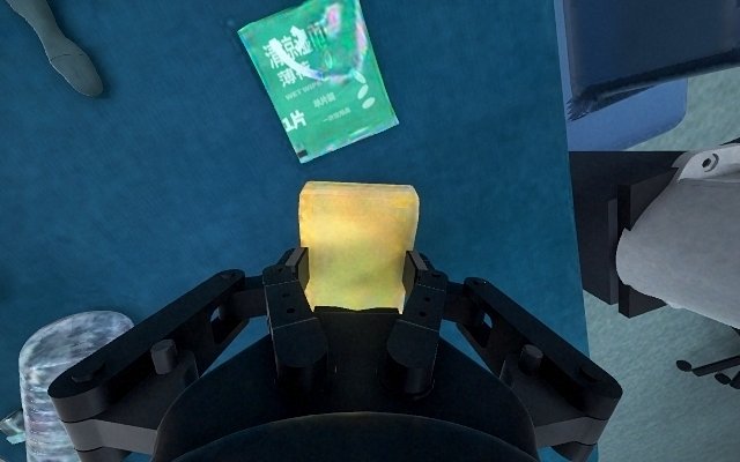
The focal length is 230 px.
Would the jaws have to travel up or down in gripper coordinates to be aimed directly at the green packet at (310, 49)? up
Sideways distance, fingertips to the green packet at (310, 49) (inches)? left by 1.3 in
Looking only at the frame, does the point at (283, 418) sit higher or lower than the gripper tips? lower
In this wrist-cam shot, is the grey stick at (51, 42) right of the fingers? no
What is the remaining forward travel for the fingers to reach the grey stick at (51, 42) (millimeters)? ~52 mm
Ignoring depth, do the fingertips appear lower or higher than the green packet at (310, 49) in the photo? lower
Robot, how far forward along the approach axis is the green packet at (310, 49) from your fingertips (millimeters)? ~68 mm
